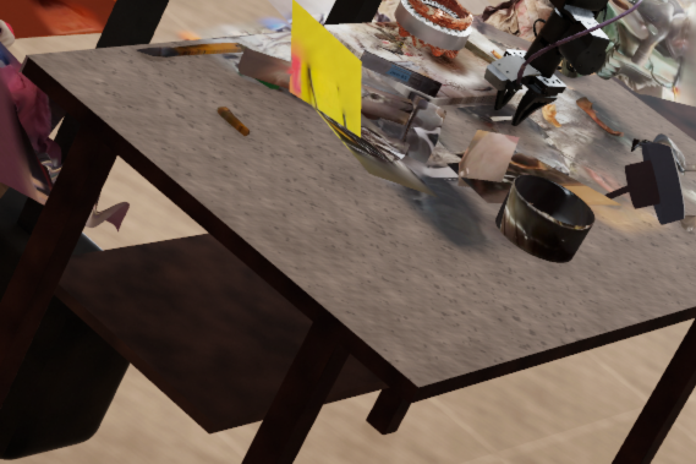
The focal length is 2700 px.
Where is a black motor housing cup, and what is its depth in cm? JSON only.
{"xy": [535, 233], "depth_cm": 404.6}
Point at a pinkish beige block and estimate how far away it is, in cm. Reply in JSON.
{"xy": [487, 157], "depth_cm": 414.0}
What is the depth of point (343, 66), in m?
4.067
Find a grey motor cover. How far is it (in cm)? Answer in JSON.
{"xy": [666, 189], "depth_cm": 430.6}
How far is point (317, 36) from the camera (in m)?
4.126
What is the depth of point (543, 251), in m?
4.057
